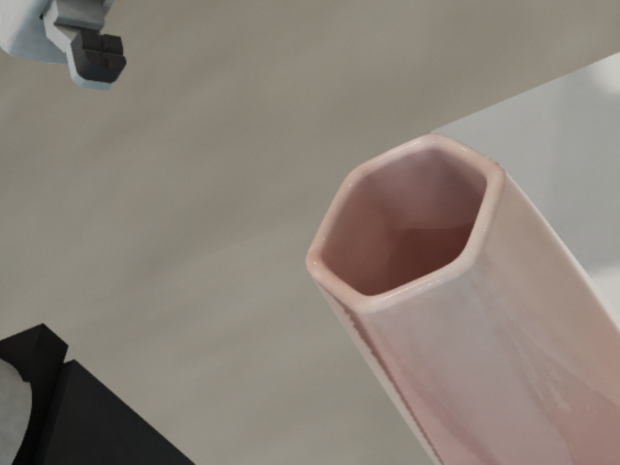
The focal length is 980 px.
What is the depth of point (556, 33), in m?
1.97
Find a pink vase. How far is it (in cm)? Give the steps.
Pixel: (480, 361)
Edge pixels: (404, 419), (589, 276)
Size in pixels = √((589 − 404)² + (419 − 276)²) = 234 px
Real size ≈ 7.1 cm
Distance = focal length × real size ÷ size in pixels = 980 × 7.1 ÷ 234 = 29.7 cm
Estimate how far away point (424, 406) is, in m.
0.28
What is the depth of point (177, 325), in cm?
194.2
